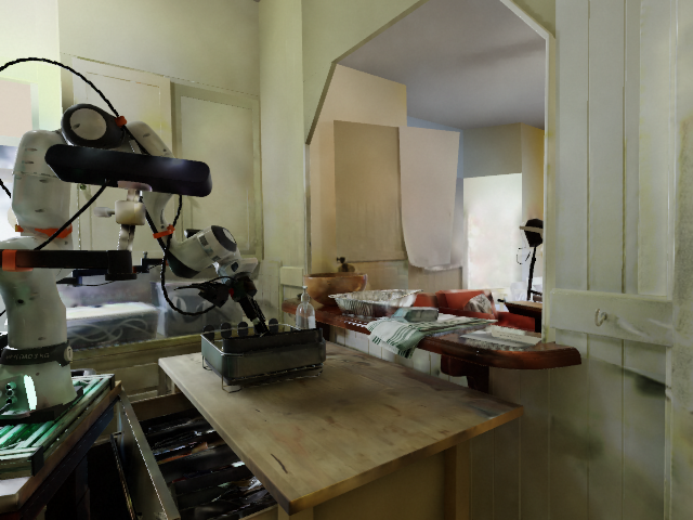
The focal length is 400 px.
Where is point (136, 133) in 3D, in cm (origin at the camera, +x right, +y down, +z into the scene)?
(-51.5, -31.0, 98.8)

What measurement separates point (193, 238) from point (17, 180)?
0.392 m

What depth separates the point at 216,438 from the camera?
3.954ft

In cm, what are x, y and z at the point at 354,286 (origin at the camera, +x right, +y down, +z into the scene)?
(3.3, 10.8, 164.1)

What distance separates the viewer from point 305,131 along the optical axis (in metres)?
1.956

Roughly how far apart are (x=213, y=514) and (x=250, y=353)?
14.78 inches

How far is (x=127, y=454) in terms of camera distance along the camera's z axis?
108.7cm

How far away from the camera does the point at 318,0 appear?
1.828 m

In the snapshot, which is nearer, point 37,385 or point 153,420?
point 37,385

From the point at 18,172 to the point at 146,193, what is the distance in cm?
25.6

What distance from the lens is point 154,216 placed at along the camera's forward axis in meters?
1.059

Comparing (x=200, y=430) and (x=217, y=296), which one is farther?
(x=200, y=430)

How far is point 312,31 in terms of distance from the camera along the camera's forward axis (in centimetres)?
188.1

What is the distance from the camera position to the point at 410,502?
0.938 metres

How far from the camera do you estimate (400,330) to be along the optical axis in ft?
3.915

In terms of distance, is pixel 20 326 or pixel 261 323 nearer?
pixel 20 326

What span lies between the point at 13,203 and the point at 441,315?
1205mm
